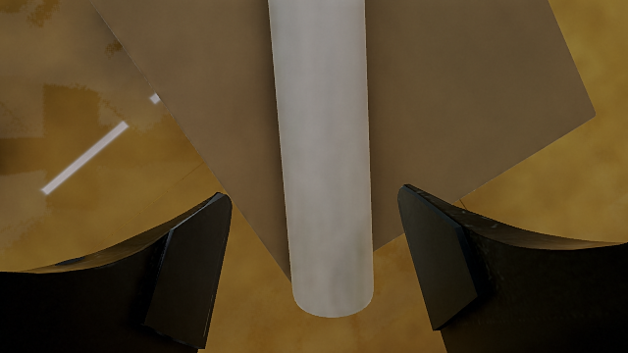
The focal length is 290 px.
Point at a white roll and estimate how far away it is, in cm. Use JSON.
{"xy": [336, 131], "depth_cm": 17.2}
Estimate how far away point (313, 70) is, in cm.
16.5
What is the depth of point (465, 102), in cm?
23.3
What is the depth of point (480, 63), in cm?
22.8
